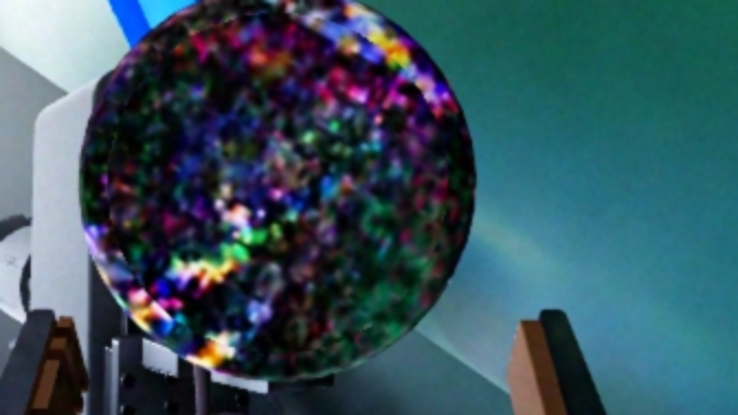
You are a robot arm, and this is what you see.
extra camera distance point [589, 23] compared to point [280, 378] (millimetres):
248
closest to lens, point [664, 58] or the speckled round disc at [220, 146]:
speckled round disc at [220, 146]
range the speckled round disc at [220, 146] to point [330, 253] (millimetres):
28
point-to-point distance point [664, 58]–point [73, 258] (millimetres):
268
additional distance point [598, 260] beyond point [73, 258] (millimetres):
266
point [330, 253] depth (millimetres):
156
real distance point [664, 128] to point [598, 260] (millimetres):
126
